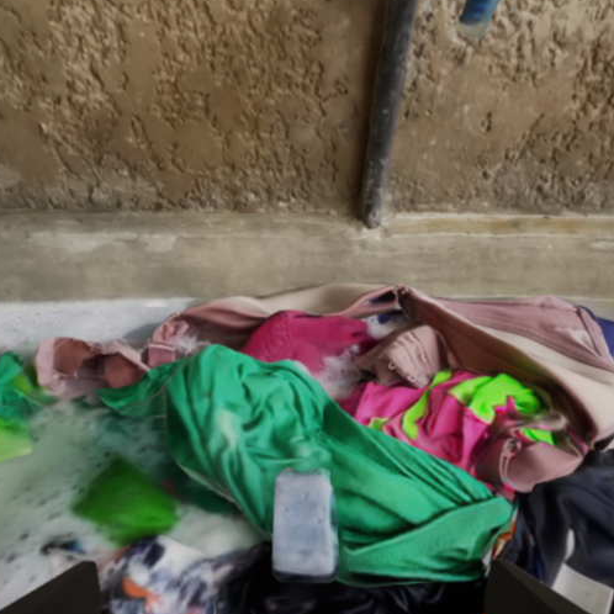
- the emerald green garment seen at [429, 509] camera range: 24.1 centimeters
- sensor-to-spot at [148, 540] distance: 25.9 centimeters
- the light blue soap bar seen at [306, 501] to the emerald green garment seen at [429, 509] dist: 6.9 centimeters
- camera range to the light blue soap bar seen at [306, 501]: 23.6 centimeters
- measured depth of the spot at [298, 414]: 30.3 centimeters
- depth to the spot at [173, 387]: 29.7 centimeters
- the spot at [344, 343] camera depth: 40.6 centimeters
